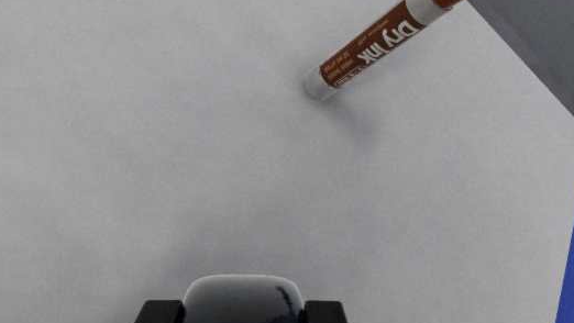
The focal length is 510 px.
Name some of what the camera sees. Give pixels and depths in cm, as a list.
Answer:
- orange brown marker [353,58]: 25.2 cm

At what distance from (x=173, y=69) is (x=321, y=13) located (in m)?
0.114

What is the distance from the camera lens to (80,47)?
22.3 centimetres

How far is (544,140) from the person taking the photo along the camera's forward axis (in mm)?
402

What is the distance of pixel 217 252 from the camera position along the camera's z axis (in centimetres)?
22.7

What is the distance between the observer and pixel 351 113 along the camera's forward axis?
300 millimetres

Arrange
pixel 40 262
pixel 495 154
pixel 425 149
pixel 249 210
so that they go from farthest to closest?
pixel 495 154 → pixel 425 149 → pixel 249 210 → pixel 40 262

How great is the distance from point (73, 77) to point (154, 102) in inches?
1.45

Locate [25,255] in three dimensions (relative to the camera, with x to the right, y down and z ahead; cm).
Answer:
(-9.6, 3.5, 18.6)

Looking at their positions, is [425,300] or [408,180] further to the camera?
[408,180]

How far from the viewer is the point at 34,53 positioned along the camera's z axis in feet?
0.691

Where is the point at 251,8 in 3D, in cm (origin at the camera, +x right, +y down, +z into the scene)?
(-2.0, -8.6, 28.4)

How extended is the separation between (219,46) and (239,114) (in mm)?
39

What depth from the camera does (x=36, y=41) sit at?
0.698 feet

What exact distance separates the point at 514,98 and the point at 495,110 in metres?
0.031

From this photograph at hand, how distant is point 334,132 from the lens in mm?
288

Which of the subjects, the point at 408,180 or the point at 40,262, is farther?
the point at 408,180

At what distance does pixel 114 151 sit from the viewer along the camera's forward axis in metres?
0.216
